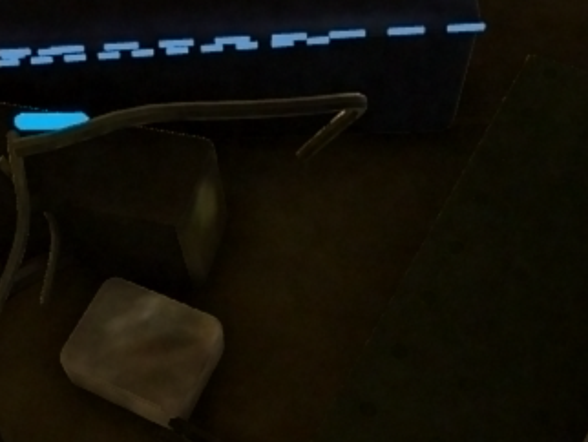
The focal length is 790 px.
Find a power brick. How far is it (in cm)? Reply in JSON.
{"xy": [148, 340], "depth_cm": 29.3}
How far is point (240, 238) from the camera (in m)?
0.33
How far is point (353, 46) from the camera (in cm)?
30.9
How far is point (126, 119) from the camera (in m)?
0.26
